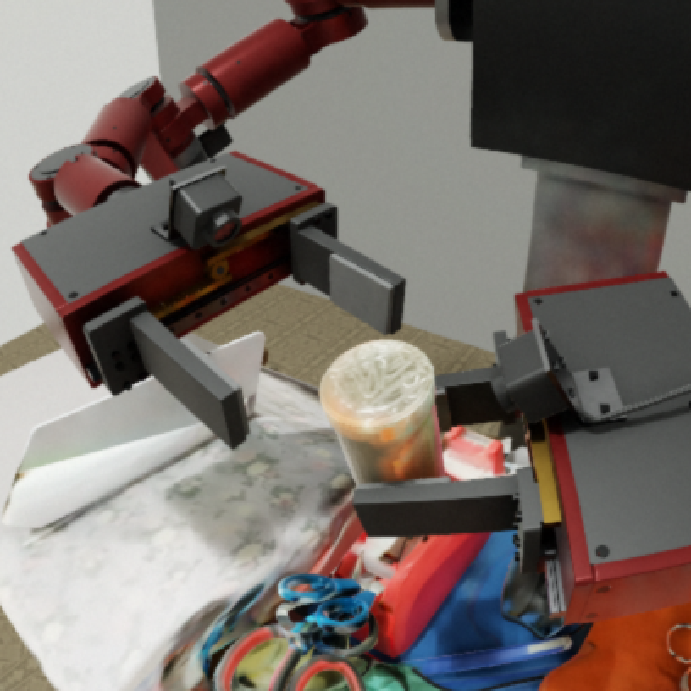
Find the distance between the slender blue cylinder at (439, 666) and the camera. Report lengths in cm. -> approximately 33.3 cm
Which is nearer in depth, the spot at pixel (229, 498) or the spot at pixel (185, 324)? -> the spot at pixel (185, 324)
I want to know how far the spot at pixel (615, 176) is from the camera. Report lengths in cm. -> approximately 44.6 cm
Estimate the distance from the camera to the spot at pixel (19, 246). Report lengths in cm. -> approximately 23.4 cm
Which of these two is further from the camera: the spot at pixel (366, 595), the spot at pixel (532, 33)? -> the spot at pixel (532, 33)
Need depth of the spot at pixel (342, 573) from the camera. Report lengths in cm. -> approximately 34.4 cm
